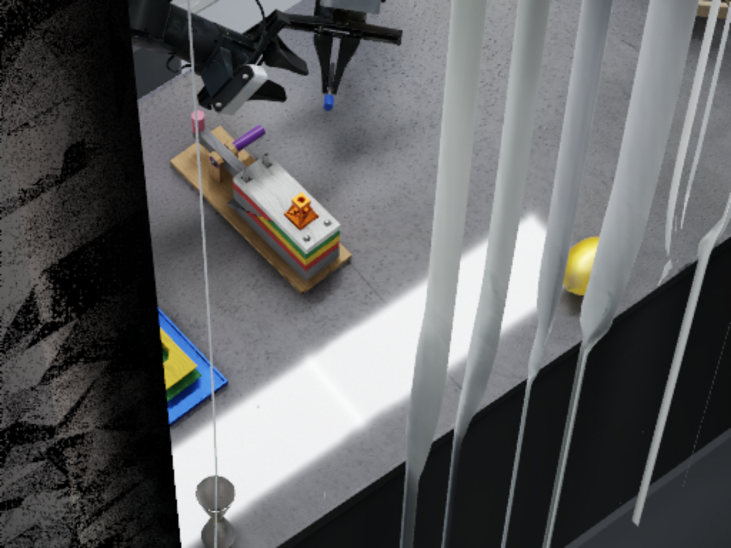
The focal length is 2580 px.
Give me the depth of the white slab at pixel 266,186.
Options: 3.2 metres | 1.9 metres
Answer: 3.2 metres
I'd like the distance from the camera to the derrick at pixel 296,213.
Options: 3.2 metres | 1.5 metres
Answer: 3.2 metres
Check: pixel 366,213 nearer than 1.5 metres to camera?
Options: Yes | No
Answer: No
Determine whether pixel 214,298 is positioned at a distance of less than 2 metres from the camera.
Options: No | Yes
Answer: No
What is the distance between the camera and pixel 616,92?
Options: 6.5 metres | 23.2 metres | 12.2 metres | 3.4 metres
Answer: 3.4 metres
What's the as-the-crow-flies distance from pixel 353,276 to pixel 600,116?
Options: 0.8 metres | 0.4 metres
Answer: 0.4 metres
